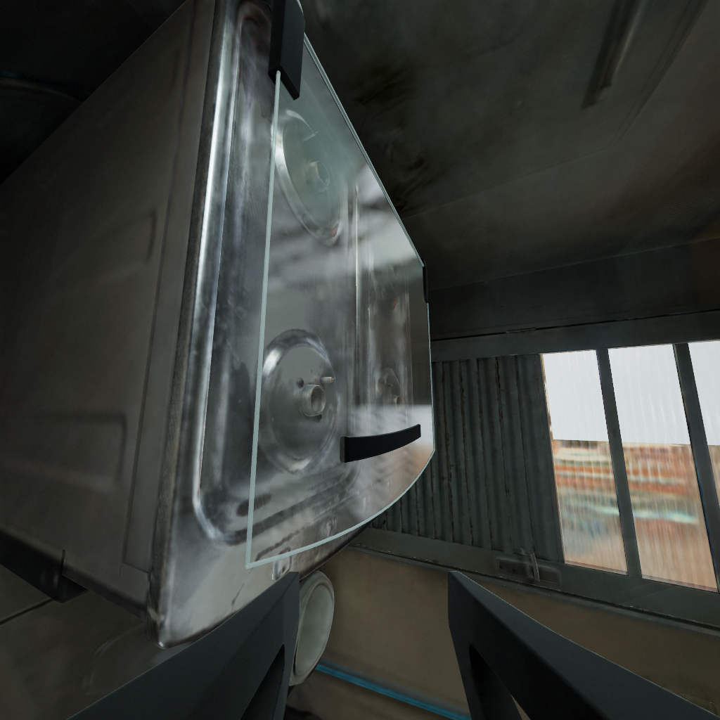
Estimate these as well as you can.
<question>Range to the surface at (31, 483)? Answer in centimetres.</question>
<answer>23.2 centimetres</answer>
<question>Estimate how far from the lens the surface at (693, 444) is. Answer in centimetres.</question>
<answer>73.9 centimetres</answer>
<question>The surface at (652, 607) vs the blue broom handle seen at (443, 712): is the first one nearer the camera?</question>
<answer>yes</answer>
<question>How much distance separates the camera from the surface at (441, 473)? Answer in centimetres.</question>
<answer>100.7 centimetres</answer>
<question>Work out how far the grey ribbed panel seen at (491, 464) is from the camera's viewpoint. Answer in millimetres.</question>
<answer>949 millimetres</answer>
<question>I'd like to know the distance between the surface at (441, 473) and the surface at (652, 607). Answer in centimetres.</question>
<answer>59.8 centimetres</answer>
